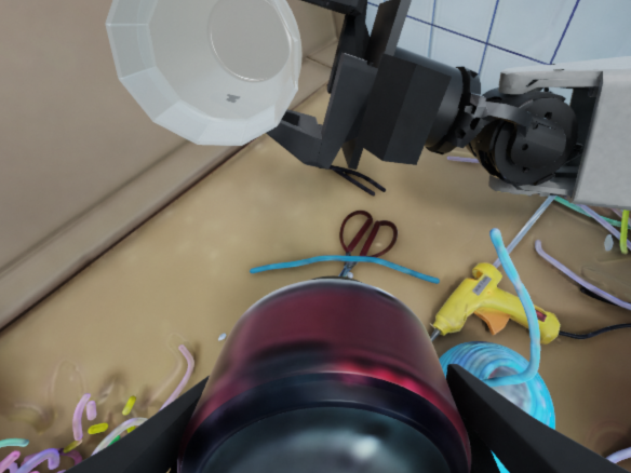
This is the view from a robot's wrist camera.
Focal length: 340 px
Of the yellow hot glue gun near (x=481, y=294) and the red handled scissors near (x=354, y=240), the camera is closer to the yellow hot glue gun.
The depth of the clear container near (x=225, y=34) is 15 centimetres.
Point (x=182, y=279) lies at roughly 47 centimetres from the camera.
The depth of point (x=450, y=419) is 7 centimetres.
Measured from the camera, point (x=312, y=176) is 53 centimetres away.
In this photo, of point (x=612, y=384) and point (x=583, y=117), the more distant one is point (x=612, y=384).
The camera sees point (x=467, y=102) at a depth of 21 centimetres.
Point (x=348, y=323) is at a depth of 8 centimetres.
